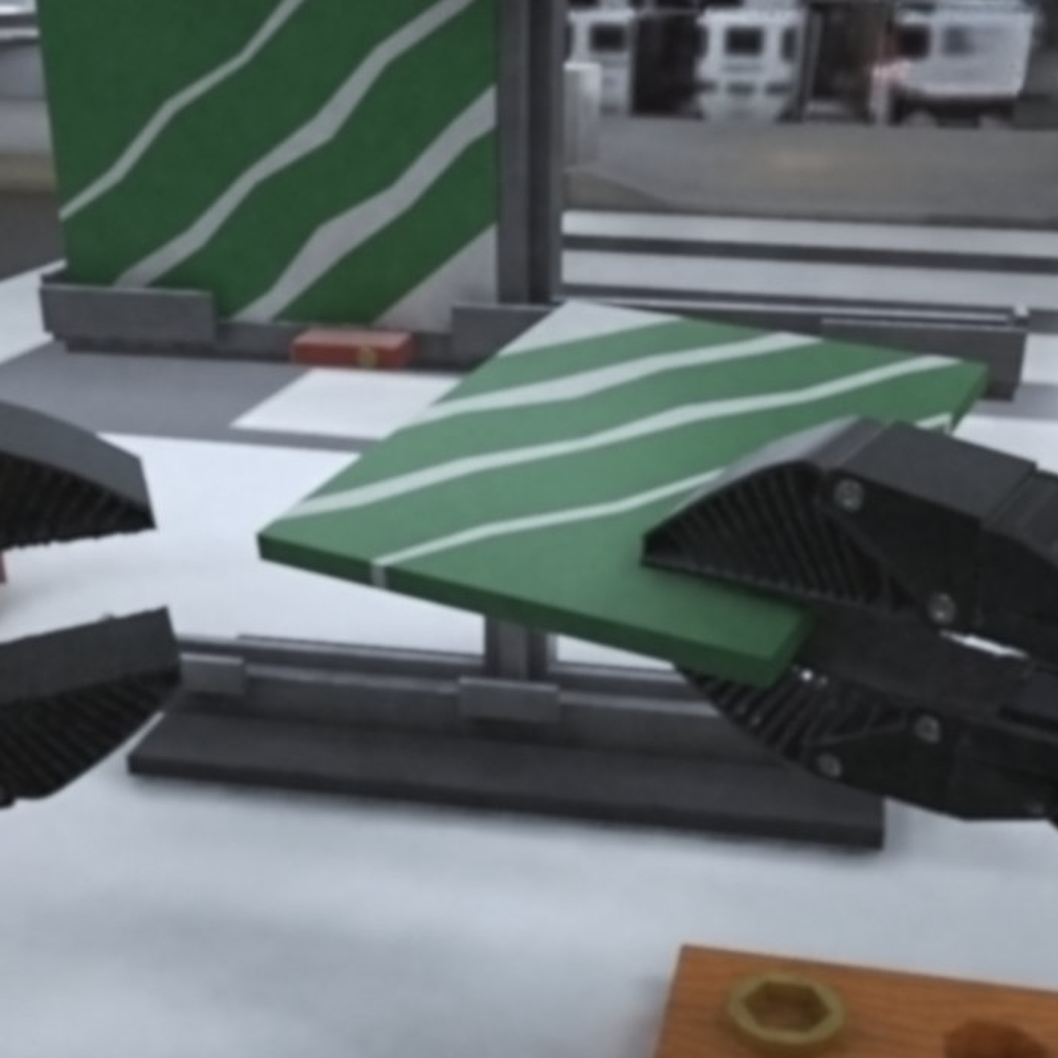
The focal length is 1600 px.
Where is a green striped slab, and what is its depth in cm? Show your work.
Location: (198, 109)
Endpoints: (49, 127), (496, 128)
Size in the image = √((496 − 49)² + (128 − 127)²) = 447 px
Physical size ≈ 15.0 cm
Distance = focal length × physical size ÷ size in the image = 1600 × 15.0 ÷ 447 = 53.7 cm
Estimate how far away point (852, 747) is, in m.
0.32
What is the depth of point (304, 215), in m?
0.52
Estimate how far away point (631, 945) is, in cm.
48.9
